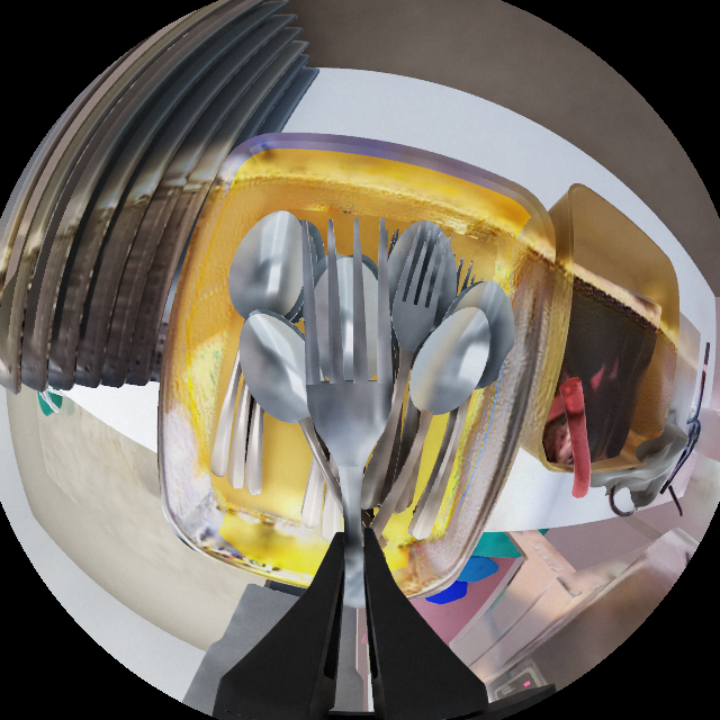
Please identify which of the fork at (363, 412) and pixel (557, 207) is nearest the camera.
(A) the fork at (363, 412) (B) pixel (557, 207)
A
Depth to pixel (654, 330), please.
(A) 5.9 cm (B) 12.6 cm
B
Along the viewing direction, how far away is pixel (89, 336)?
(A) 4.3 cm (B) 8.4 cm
B
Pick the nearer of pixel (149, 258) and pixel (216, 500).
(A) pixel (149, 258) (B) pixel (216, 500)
A
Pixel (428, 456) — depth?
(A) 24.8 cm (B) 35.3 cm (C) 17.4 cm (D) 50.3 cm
C
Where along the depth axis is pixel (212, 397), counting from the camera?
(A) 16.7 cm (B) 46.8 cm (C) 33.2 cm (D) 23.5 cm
A
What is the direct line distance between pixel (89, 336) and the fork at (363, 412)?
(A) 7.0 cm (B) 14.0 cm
B
